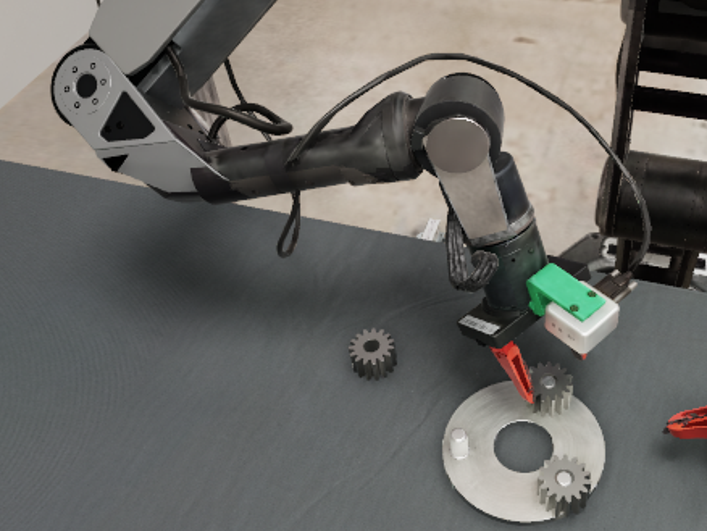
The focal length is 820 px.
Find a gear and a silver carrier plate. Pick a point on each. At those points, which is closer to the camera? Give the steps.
Gear: at (367, 359), depth ≈ 74.2 cm
Silver carrier plate: at (481, 486), depth ≈ 67.1 cm
Compare the depths: 67.1 < 74.2
Closer: silver carrier plate
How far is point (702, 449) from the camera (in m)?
0.695
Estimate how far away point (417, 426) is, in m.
0.721
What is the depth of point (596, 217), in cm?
114.7
